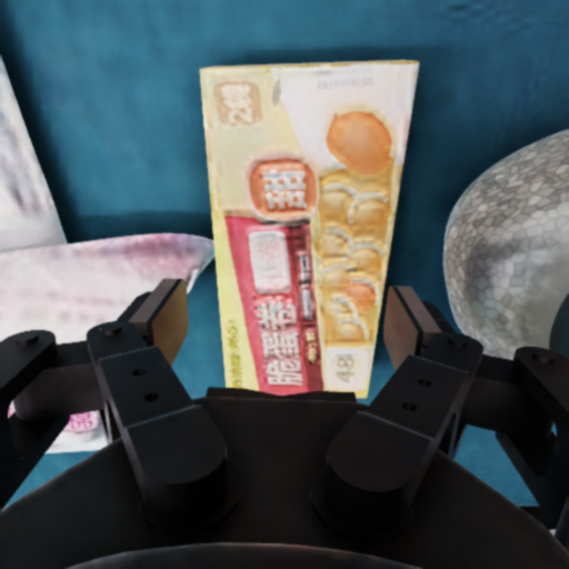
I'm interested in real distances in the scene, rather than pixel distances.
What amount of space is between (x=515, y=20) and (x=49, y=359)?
0.190 m

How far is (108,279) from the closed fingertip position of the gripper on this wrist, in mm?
74

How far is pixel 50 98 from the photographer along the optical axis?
0.578 feet

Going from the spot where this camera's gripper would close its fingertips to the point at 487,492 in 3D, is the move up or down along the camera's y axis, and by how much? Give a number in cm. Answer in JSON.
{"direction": "down", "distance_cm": 2.4}

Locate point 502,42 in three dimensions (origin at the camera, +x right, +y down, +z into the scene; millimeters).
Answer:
(82, -91, 164)

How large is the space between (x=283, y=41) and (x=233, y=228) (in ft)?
0.239

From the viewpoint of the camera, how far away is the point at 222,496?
6.3 cm

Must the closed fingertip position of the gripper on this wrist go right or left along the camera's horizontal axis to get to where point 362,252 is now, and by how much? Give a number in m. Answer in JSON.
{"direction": "right", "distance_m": 0.031}

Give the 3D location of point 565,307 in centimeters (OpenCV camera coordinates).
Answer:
(7.6, 0.6, 11.9)

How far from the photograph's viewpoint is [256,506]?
64 millimetres

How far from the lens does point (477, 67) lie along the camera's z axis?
0.168 metres

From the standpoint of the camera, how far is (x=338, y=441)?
0.212 feet

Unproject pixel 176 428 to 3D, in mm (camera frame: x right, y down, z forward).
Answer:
(-16, 22, 67)

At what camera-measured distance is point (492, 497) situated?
0.067 metres

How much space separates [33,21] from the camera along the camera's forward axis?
0.164 m

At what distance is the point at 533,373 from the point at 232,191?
0.384 ft

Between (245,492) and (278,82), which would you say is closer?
(245,492)

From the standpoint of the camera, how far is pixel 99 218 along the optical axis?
0.200m

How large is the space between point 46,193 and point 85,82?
0.155ft

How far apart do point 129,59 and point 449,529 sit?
182 millimetres

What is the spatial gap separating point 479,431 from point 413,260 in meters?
0.123

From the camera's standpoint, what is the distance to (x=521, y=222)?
132 millimetres

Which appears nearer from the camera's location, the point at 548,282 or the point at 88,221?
the point at 548,282

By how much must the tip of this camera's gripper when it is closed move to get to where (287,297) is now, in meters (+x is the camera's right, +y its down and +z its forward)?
(0.001, -0.002, 0.032)

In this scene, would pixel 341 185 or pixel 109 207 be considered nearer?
pixel 341 185

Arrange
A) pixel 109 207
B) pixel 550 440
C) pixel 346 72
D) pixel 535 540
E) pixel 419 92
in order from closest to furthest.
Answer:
pixel 535 540 → pixel 550 440 → pixel 346 72 → pixel 419 92 → pixel 109 207

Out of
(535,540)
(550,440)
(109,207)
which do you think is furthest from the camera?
(109,207)
